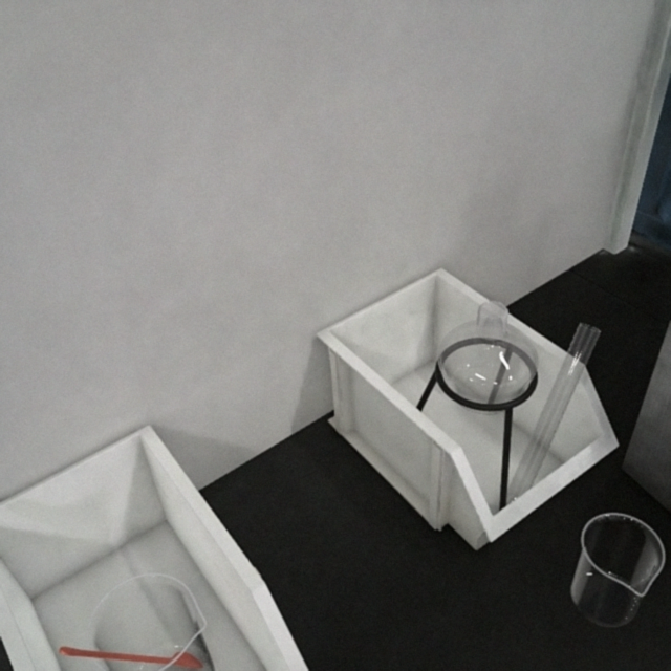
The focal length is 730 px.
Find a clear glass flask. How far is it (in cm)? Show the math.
Pixel: (494, 370)
Edges: (459, 326), (519, 396)
Size in pixels = sqrt((519 - 459)^2 + (396 - 326)^2) = 92 px
Real size ≈ 7.1 cm
Depth = focal length * real size / size in pixels = 730 * 7.1 / 92 = 56.3 cm
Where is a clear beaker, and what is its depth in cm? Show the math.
Pixel: (617, 553)
Edges: (588, 618), (637, 519)
Size in pixels = sqrt((637 - 588)^2 + (618 - 519)^2) = 110 px
Real size ≈ 8.5 cm
Depth = focal length * real size / size in pixels = 730 * 8.5 / 110 = 56.4 cm
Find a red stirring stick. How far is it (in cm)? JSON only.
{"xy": [111, 655], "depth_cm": 46.2}
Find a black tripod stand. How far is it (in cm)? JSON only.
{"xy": [512, 403], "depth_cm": 55.4}
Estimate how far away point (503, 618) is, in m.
0.56
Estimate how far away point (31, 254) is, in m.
0.45
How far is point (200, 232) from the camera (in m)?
0.52
